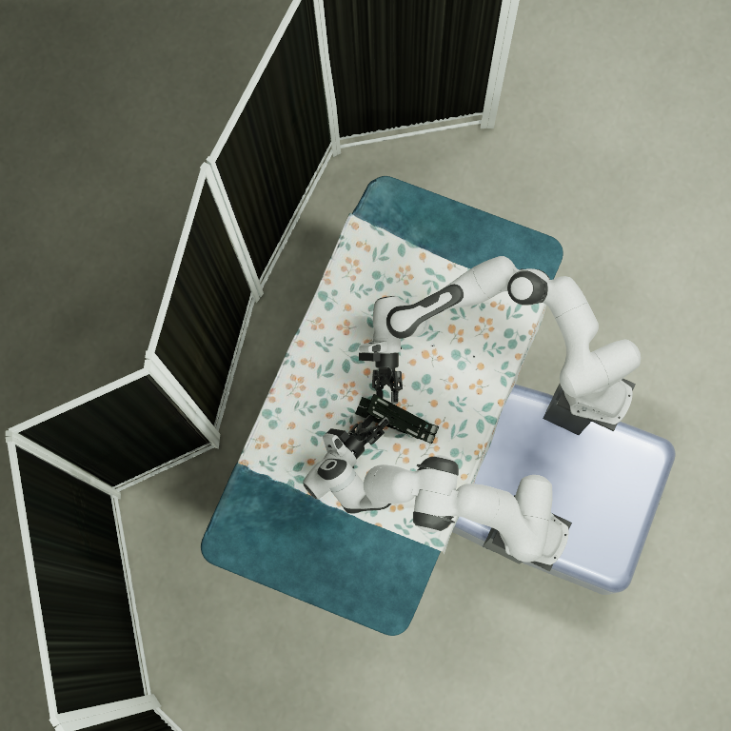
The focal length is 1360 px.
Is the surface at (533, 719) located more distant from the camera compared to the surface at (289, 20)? Yep.
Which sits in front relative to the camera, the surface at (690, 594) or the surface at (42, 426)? The surface at (42, 426).
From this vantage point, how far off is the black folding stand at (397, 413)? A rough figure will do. 436 cm.
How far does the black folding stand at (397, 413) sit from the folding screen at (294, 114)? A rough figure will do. 105 cm.
